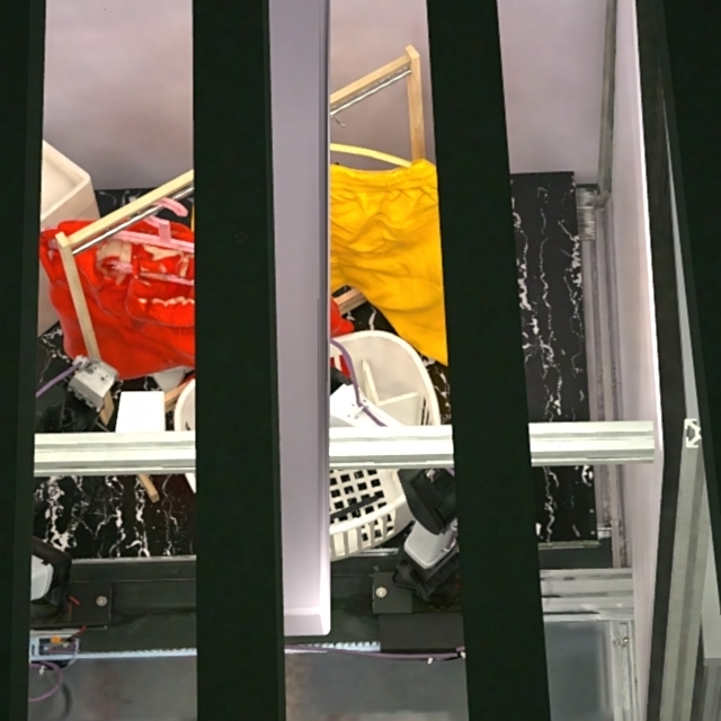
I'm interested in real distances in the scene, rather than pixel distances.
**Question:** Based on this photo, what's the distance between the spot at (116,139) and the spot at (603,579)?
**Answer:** About 1.10m.

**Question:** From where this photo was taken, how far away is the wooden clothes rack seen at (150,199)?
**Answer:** 4.09m from the camera.

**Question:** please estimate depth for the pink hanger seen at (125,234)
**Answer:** Looks like 4.22m.

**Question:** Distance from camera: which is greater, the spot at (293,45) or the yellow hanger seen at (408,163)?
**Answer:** I'd go with the yellow hanger seen at (408,163).

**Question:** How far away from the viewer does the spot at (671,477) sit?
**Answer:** The camera is 5.34m from the spot at (671,477).

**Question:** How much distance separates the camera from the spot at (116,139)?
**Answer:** I'd estimate 4.69m.

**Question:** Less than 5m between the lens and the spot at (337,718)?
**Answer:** yes

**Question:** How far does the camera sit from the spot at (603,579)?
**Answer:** Approximately 4.40m.

